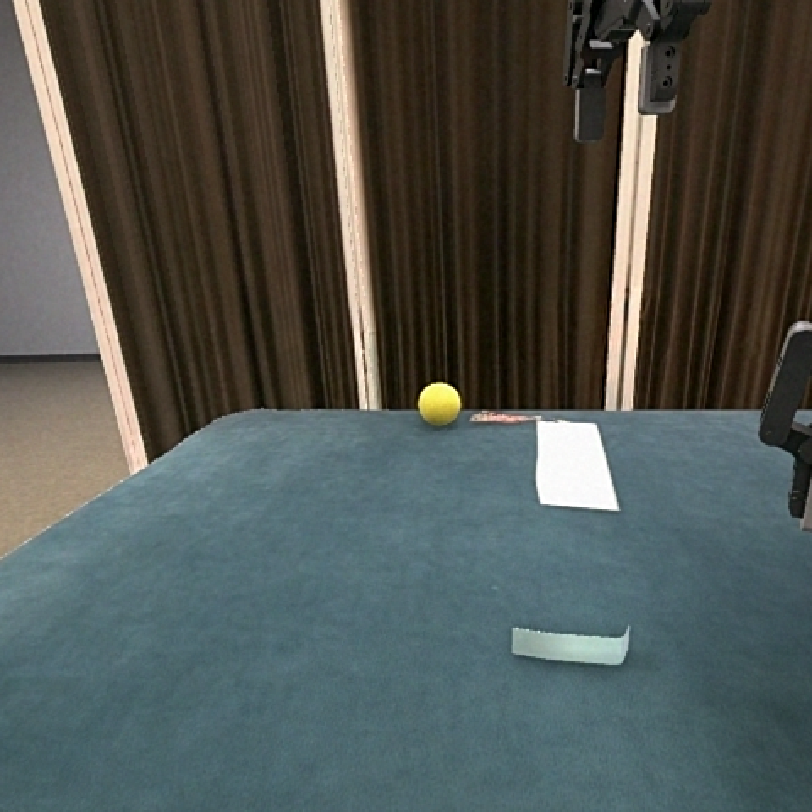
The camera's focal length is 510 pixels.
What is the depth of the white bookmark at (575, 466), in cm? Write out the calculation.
Actual span ≈ 6.9 cm
Opposite edges: (536, 466), (607, 466)
Apparent span = 607 - 536 = 71 px
Depth = focal length * actual span / apparent span = 510 * 6.9 / 71 = 49.6 cm
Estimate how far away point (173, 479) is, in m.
0.54
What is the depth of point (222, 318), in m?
1.05
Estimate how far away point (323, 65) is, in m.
1.06
